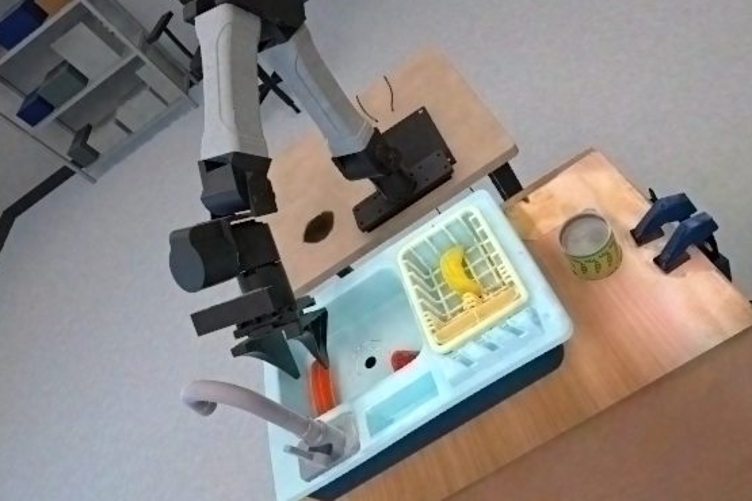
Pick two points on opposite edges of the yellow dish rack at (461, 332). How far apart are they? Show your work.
True size ≈ 13.0 cm
Opposite edges: (414, 305), (505, 251)
Size in pixels = √((505 - 414)² + (305 - 251)²) = 106 px
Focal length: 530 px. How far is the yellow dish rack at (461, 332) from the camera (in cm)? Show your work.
Depth = focal length · true size / size in pixels = 530 · 13.0 / 106 = 65.0 cm
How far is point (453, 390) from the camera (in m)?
0.575
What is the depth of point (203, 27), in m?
0.643
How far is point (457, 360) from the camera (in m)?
0.576
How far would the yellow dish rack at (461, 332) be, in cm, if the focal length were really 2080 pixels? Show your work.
Depth = focal length · true size / size in pixels = 2080 · 13.0 / 106 = 255.1 cm
